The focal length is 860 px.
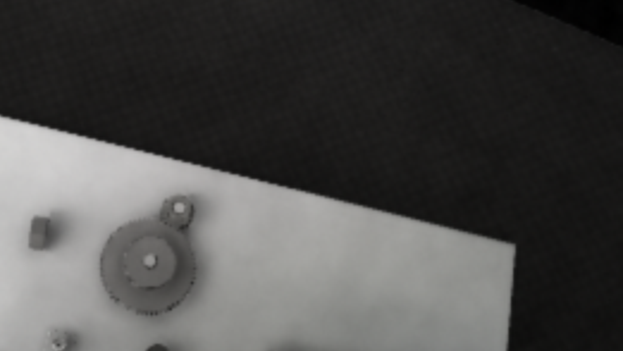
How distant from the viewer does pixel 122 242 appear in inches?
21.61

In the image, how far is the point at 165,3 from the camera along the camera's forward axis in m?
0.627

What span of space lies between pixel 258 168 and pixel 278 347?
123 mm

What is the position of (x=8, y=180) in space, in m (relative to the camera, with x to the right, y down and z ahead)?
(-0.201, 0.004, 0.550)

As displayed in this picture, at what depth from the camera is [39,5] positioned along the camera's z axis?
23.65 inches

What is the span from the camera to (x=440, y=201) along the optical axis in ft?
2.080

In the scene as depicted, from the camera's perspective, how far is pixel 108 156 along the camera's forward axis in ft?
1.882

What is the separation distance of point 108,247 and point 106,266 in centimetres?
1.3

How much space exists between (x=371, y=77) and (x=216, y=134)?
125mm

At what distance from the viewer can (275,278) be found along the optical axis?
57.9 cm

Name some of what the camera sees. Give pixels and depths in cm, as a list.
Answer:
- large grey gear [142, 297]: 54.2 cm

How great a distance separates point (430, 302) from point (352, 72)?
6.76 inches

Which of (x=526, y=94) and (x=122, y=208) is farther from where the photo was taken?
(x=526, y=94)

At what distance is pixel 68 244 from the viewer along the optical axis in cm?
54.9

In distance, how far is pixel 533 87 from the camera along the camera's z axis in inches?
26.79

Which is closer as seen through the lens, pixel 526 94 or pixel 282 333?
pixel 282 333

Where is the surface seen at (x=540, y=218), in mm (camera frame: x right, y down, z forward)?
(156, 29, 650)
